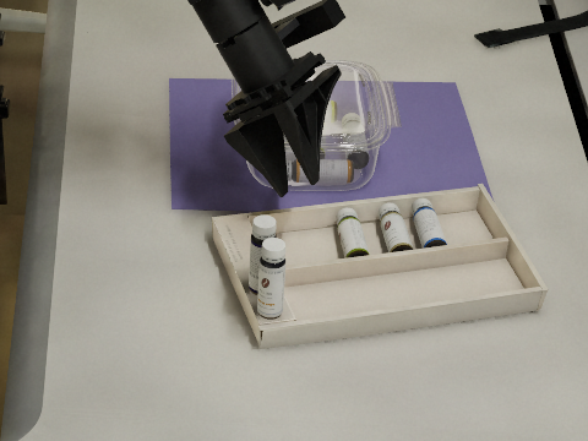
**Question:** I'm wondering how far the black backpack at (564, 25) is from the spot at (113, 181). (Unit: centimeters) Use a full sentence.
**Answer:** Between the spot at (113, 181) and the black backpack at (564, 25), the distance is 63 cm.

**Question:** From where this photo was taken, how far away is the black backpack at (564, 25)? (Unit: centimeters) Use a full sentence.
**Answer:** Relative to the camera, the black backpack at (564, 25) sits at a depth of 236 cm.

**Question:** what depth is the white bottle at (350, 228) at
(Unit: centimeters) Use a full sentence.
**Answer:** By my estimate, the white bottle at (350, 228) is 195 cm from the camera.

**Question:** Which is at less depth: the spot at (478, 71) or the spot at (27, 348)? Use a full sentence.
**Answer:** Comparing how far the spot at (478, 71) and the spot at (27, 348) are from the camera, the nearer is the spot at (27, 348).

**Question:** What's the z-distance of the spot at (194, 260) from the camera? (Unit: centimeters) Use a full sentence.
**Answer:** The distance from the camera to the spot at (194, 260) comes out to 193 cm.

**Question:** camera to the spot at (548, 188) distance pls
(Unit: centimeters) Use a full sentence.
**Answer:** Looking through the camera, the spot at (548, 188) is about 207 cm away.

